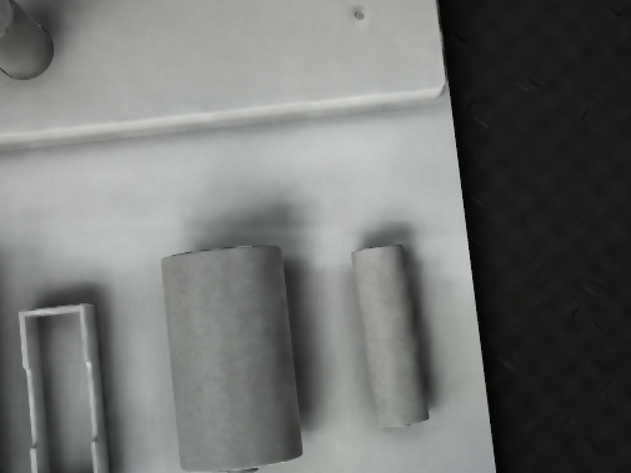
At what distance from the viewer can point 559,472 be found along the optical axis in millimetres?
309

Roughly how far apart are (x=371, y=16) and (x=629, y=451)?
14.8 centimetres

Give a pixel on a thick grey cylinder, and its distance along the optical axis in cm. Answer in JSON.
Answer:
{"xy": [245, 300], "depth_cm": 27.6}

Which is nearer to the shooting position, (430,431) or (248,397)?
(248,397)

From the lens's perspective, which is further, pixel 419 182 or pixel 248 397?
pixel 419 182

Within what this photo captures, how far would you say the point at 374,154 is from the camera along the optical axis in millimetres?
311

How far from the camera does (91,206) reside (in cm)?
31.1

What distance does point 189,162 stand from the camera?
311 mm

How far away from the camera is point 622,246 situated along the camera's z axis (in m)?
0.31

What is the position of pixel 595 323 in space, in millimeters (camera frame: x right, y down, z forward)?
(83, 26, 312)

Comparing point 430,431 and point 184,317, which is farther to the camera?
point 430,431

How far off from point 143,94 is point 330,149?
0.186 feet

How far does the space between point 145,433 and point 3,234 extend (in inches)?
2.83

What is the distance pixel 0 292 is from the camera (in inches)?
12.17

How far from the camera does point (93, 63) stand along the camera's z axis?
0.986ft

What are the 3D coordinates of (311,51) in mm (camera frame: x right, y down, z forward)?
(-1, -53, 300)

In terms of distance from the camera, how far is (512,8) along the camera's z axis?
1.053ft

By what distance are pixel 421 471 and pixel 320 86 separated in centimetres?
11.4

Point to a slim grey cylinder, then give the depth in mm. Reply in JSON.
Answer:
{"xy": [379, 265], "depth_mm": 293}
